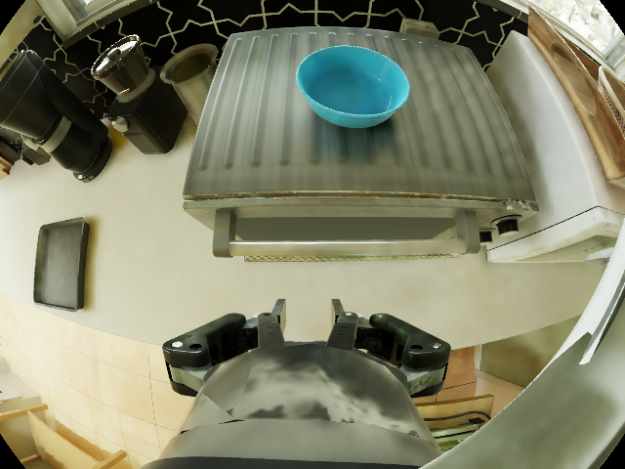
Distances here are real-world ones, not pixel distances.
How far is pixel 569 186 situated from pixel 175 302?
28.06 inches

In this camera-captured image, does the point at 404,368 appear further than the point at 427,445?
Yes

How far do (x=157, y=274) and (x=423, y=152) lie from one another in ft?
1.735

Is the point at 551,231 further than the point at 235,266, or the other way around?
the point at 235,266

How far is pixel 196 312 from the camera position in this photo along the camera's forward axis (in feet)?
1.479

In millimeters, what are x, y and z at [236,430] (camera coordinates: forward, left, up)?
(33, 13, -33)

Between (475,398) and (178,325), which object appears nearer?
(178,325)

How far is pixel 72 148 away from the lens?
1.382ft

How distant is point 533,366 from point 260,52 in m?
1.454

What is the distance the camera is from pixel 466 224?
0.230m

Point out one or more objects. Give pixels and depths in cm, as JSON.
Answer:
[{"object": "tall black coffee appliance", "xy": [77, 151], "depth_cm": 44.0}, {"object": "blue bowl", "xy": [337, 93], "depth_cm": 25.8}, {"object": "coffee grinder", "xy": [147, 100], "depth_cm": 40.2}, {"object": "baking tray", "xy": [62, 281], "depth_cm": 46.3}]

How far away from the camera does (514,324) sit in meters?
0.425

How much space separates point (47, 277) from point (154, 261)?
0.470 metres

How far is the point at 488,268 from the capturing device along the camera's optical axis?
45.9cm

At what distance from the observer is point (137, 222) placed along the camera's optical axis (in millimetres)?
500

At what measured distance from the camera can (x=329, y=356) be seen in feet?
0.198

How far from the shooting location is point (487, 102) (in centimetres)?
26.6

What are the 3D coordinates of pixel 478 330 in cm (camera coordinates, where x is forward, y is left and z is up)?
(42.8, -34.5, -20.0)
